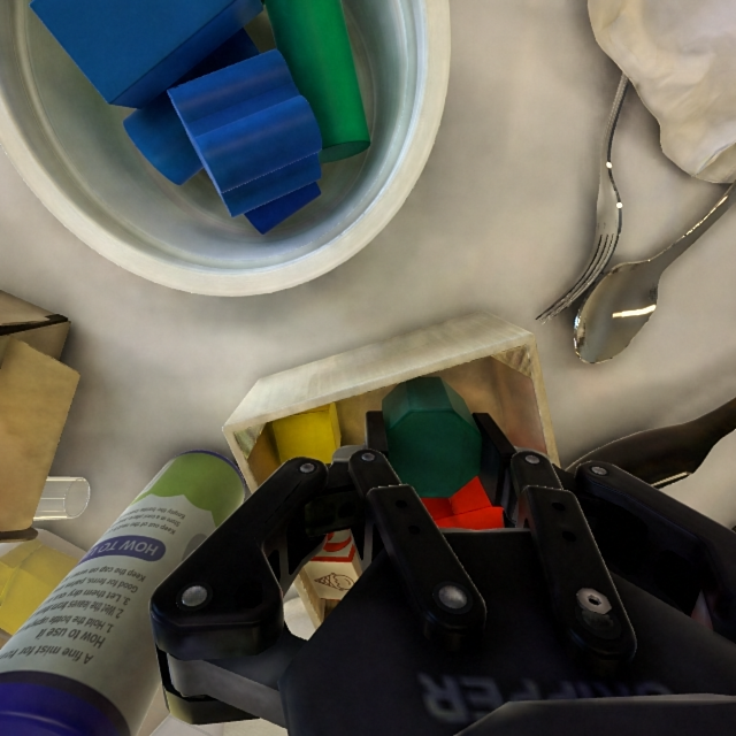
Q: closer to camera: the blue clover block at column 275, row 154 or the silver fork at column 611, row 217? Tell me briefly.
A: The blue clover block, it seems.
Q: closer to camera: pixel column 275, row 528 or pixel column 5, row 316? Tell me briefly.
A: Pixel column 275, row 528, it seems.
Q: closer to camera: pixel column 250, row 346 or pixel column 117, row 196? Tell me briefly.
A: Pixel column 117, row 196, it seems.
Q: closer to camera: pixel column 212, row 442 or pixel column 248, row 430? Tell me briefly.
A: Pixel column 248, row 430, it seems.
Q: closer to camera: the silver spoon at column 597, row 329 or pixel column 409, row 373? Tell me briefly.
A: Pixel column 409, row 373, it seems.
Q: What's the 3D distance the silver spoon at column 597, row 329 to the blue clover block at column 275, row 154? Tell me briefly.
A: I'd say 17.9 cm.
